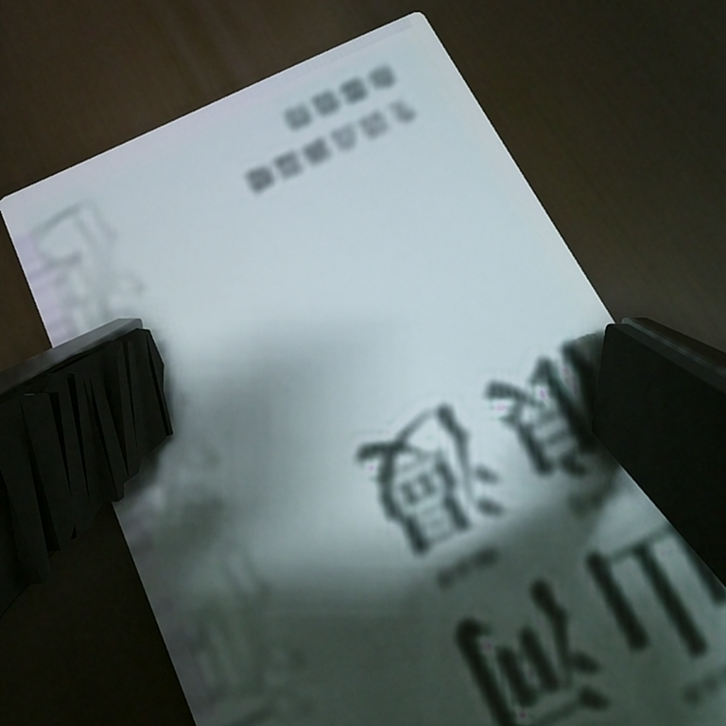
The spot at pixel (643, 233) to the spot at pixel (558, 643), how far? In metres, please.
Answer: 0.073
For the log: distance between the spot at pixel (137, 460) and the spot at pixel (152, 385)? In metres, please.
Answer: 0.012
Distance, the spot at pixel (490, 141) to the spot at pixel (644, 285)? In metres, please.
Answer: 0.040
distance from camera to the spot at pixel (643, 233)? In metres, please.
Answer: 0.097
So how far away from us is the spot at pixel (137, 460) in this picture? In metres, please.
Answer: 0.078
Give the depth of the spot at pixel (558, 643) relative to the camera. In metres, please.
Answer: 0.082
